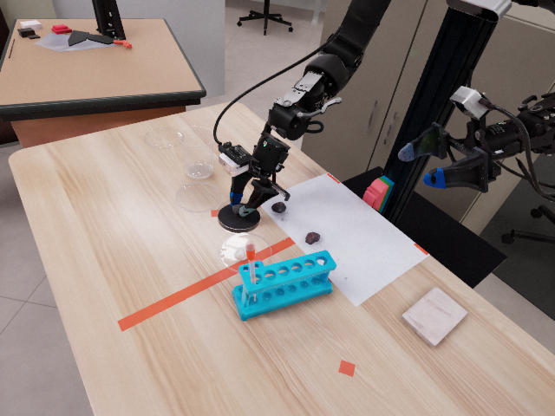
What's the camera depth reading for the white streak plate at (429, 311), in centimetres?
57.4 cm.
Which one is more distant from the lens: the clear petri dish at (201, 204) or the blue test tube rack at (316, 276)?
The clear petri dish.
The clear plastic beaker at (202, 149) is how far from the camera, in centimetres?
71.5 cm.
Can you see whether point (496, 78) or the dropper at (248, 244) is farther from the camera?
Point (496, 78).
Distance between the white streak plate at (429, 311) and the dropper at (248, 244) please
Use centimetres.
34.3 cm.
